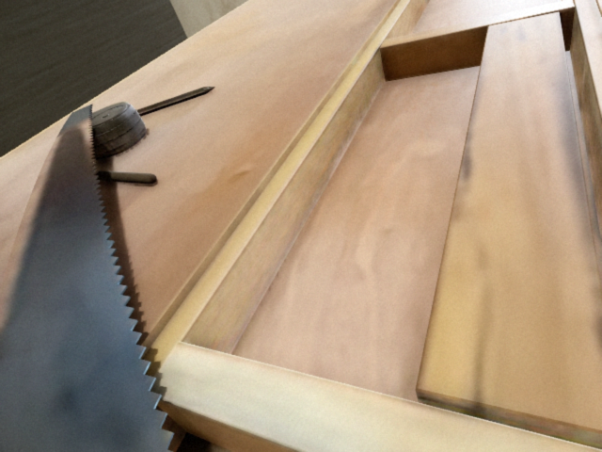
The dark pencil at (150, 109) is more remote from the camera than the spot at pixel (403, 216) by 20.6 cm.
The distance from the camera to the spot at pixel (495, 97) is 24.5 cm.
The spot at pixel (210, 298) sits 18.5 cm from the camera.
The camera sees the spot at pixel (332, 342) at a depth of 18.8 cm.
Measured in 3D, the distance from the dark pencil at (150, 109) to the spot at pixel (403, 216) is 34.0 cm.
